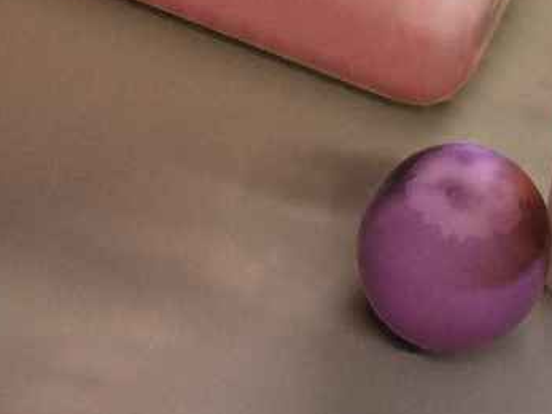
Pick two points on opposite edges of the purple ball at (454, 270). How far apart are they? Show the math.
Actual size ≈ 5.6 cm
Opposite edges: (454, 141), (454, 351)
Size in pixels = 351 - 141 = 210 px
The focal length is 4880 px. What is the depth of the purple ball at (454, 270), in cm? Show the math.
Distance from the camera = focal length · actual size / size in pixels = 4880 · 5.6 / 210 = 130.1 cm
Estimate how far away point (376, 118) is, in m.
1.358
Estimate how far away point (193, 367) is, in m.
1.304
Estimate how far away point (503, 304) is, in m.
1.278
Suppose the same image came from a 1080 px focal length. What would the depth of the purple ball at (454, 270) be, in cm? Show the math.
Distance from the camera = focal length · actual size / size in pixels = 1080 · 5.6 / 210 = 28.8 cm
